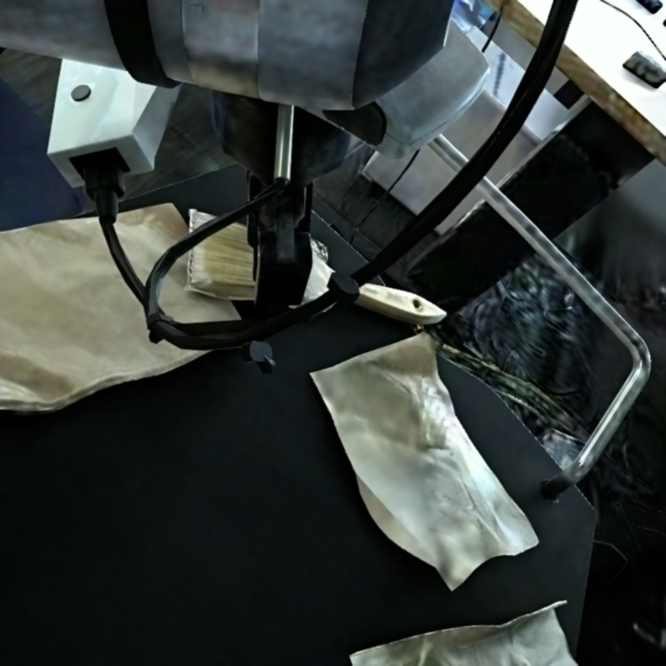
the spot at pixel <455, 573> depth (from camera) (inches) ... 16
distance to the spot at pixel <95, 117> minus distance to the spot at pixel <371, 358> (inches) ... -8
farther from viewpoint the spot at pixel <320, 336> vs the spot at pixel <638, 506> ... spot at pixel <638, 506>
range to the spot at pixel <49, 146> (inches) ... 11
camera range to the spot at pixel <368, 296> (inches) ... 20
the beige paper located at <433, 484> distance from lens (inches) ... 18
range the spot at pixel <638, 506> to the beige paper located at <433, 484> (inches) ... 57
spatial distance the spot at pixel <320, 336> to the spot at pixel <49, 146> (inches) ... 9
